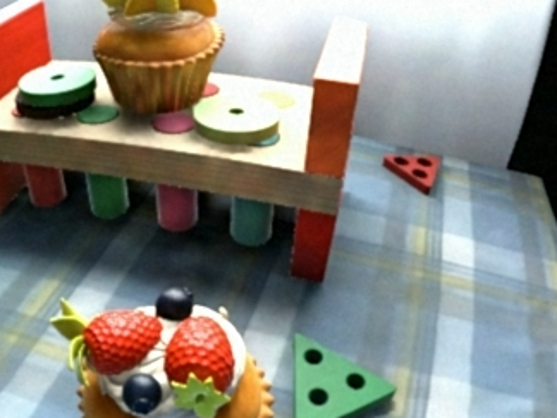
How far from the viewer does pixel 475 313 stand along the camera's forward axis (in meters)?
0.274

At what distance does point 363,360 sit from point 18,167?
23.8 centimetres

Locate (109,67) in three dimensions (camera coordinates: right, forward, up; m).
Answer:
(-0.083, 0.259, 0.072)

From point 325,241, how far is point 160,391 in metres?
0.130

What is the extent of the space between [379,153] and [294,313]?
0.570 ft

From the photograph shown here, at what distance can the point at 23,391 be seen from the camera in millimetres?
209

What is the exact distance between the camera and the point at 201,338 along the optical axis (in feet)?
0.500

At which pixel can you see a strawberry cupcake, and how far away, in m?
(150,406), 0.150 m

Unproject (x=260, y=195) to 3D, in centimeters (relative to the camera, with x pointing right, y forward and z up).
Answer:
(-0.8, 25.5, 0.6)

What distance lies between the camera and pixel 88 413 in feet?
0.545

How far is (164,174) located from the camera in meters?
0.259

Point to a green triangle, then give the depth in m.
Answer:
(310, 381), 0.222 m

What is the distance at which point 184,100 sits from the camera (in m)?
0.277

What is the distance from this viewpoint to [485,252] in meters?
0.317

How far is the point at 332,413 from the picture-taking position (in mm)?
210
